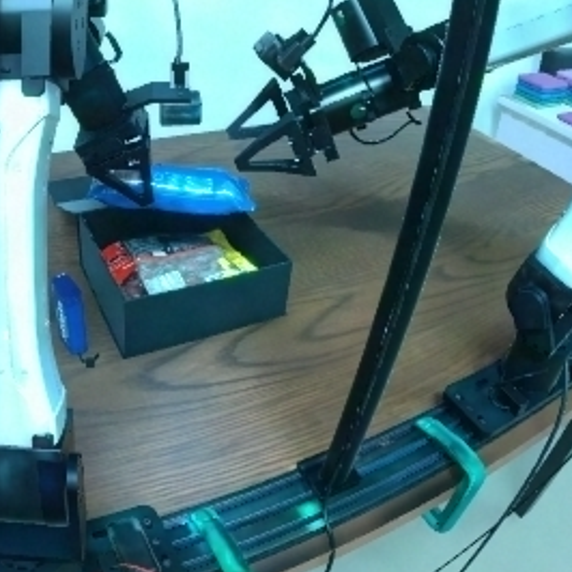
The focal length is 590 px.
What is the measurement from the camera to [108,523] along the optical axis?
41.2cm

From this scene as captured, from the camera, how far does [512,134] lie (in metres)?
1.554

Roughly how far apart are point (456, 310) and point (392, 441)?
0.842ft

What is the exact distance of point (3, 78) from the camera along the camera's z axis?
25.4 cm

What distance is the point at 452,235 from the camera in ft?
2.902

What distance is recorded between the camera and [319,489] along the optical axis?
1.571ft

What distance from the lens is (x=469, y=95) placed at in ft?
0.880

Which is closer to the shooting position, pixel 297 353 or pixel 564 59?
pixel 297 353

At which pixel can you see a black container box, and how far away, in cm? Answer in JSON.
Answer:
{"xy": [248, 302], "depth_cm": 64.9}

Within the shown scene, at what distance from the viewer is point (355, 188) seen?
3.204ft

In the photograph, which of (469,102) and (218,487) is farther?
(218,487)

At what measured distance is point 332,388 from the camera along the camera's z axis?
0.611 meters

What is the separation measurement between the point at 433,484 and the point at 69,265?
0.503 metres

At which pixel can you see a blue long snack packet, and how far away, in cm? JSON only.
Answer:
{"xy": [192, 186], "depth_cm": 61.0}

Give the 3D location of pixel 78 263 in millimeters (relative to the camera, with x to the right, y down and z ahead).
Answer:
(-265, -24, 723)

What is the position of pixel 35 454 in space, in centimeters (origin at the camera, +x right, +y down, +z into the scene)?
(-13.1, 9.6, 29.1)

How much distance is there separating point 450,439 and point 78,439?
13.31 inches

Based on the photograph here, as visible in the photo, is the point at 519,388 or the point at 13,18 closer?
the point at 13,18

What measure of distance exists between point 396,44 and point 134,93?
10.75 inches
